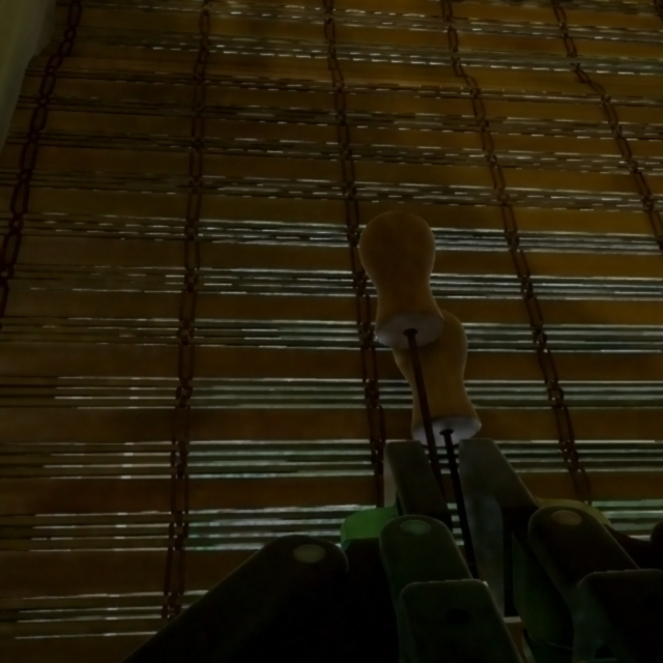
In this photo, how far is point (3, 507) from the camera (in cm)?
17.2

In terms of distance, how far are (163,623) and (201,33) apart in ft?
0.736

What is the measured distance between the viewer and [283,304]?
213mm

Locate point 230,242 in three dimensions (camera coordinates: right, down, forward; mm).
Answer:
(-30, -27, 224)

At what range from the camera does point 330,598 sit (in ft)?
0.362

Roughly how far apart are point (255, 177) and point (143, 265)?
5.0 cm

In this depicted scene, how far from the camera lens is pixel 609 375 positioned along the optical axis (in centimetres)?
21.2

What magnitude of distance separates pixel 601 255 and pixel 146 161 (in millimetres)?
148

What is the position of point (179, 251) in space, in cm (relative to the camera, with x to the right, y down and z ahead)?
(-4.5, -2.4, 22.0)

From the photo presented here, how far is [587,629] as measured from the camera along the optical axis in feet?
0.329

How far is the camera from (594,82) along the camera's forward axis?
304 mm

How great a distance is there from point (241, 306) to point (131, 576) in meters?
0.078

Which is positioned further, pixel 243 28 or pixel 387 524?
pixel 243 28

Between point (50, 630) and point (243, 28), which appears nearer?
point (50, 630)

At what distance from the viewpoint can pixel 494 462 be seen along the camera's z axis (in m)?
0.151

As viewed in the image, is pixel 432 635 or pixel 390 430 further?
pixel 390 430

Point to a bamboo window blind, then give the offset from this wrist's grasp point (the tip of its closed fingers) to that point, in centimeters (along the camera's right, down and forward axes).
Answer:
(75, 130), offset (-10.8, -10.0, 7.5)

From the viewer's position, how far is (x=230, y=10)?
30.1cm
